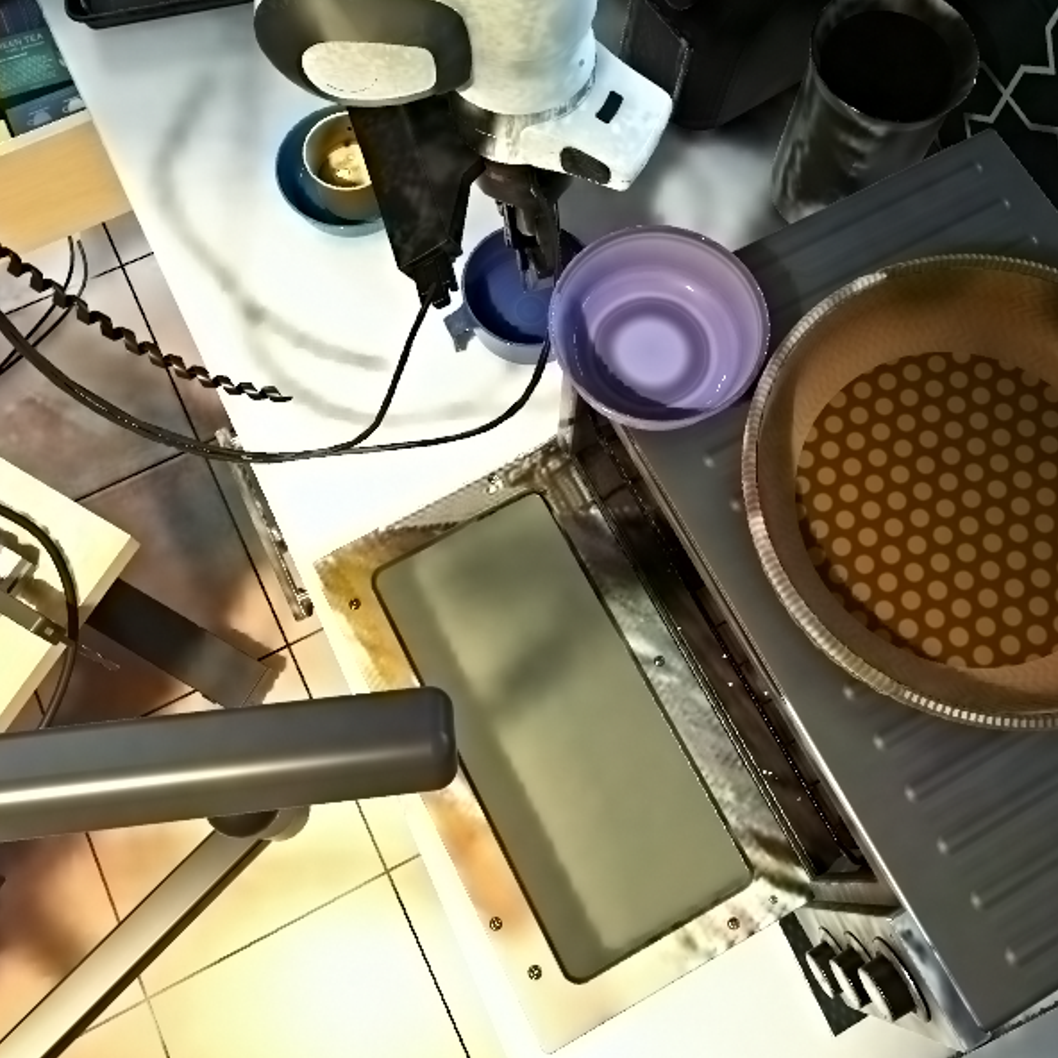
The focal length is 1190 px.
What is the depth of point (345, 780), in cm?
41.4
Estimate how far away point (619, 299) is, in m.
0.676
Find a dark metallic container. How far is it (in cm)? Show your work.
Location: (871, 75)
Opposite edges: (798, 89), (937, 129)
Span in the image = sqrt((937 - 798)^2 + (129 - 89)^2) = 145 px
Real span ≈ 10.5 cm
Depth = focal length * real span / span in the image = 1190 * 10.5 / 145 = 86.2 cm
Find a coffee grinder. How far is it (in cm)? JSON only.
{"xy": [722, 27], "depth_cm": 91.9}
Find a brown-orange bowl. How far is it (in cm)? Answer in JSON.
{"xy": [973, 447], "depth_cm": 64.7}
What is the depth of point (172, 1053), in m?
1.607
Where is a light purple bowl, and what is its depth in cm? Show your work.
Location: (658, 329)
Opposite edges: (563, 373), (753, 278)
Span in the image = sqrt((753 - 563)^2 + (373 - 278)^2) = 212 px
Real span ≈ 11.8 cm
Depth = focal length * real span / span in the image = 1190 * 11.8 / 212 = 66.2 cm
